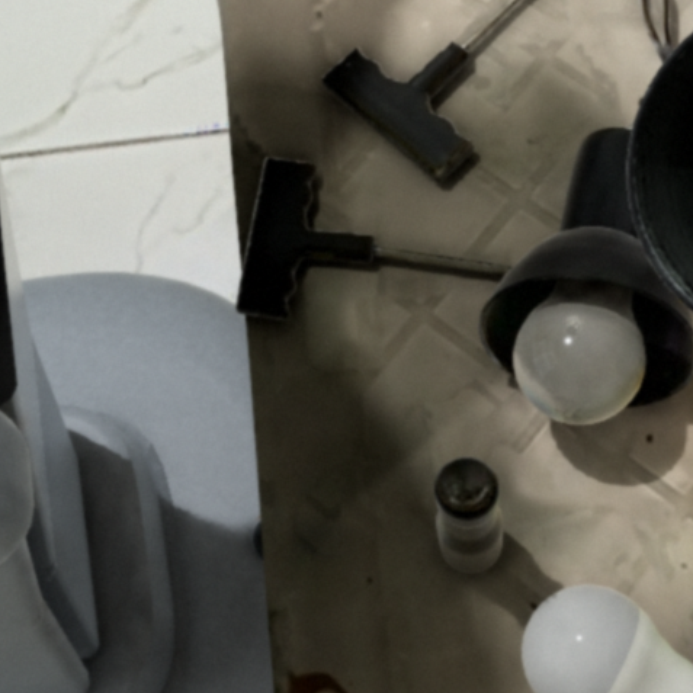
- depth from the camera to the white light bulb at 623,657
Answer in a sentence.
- Seen from the camera, the white light bulb at 623,657 lies at a depth of 66.5 centimetres.
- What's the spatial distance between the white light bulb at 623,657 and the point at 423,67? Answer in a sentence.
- The 3D distance between the white light bulb at 623,657 and the point at 423,67 comes to 31.7 centimetres.
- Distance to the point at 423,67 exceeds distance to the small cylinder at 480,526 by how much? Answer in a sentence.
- The difference in camera distance, the point at 423,67 minus the small cylinder at 480,526, is 15.5 centimetres.
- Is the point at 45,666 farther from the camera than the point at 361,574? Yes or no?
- yes
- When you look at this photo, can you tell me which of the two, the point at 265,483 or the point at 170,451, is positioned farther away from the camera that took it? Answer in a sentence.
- Out of the point at 265,483 and the point at 170,451, the one further from the camera is the point at 170,451.
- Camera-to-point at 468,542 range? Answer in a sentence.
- The point at 468,542 lies at roughly 68.2 centimetres from the camera.
